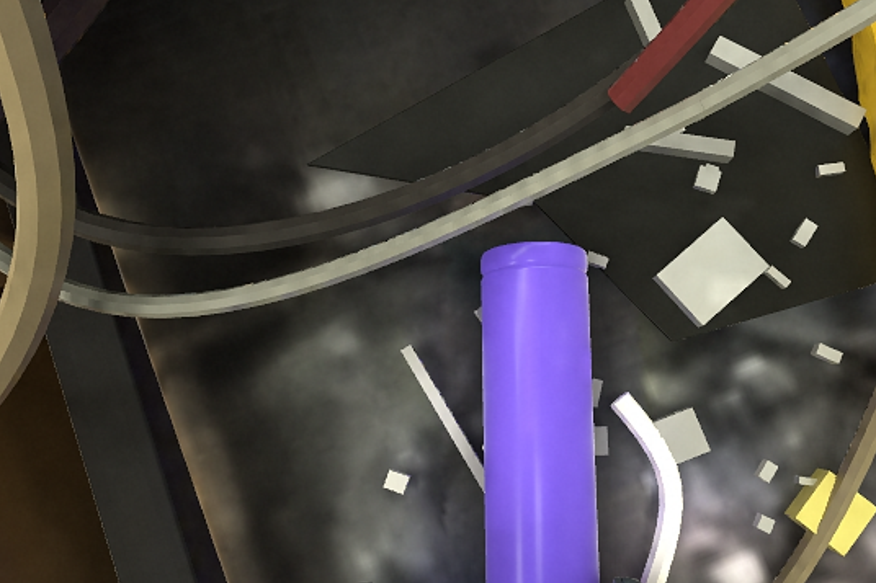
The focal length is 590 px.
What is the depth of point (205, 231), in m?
0.08
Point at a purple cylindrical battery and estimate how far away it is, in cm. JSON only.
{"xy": [540, 485], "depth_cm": 8.7}
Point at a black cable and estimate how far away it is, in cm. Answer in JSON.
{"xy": [348, 216], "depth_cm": 8.1}
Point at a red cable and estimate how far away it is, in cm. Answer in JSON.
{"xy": [700, 20], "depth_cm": 6.7}
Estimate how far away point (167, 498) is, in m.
0.11
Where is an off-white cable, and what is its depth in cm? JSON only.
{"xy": [389, 252], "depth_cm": 7.9}
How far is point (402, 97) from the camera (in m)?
0.11
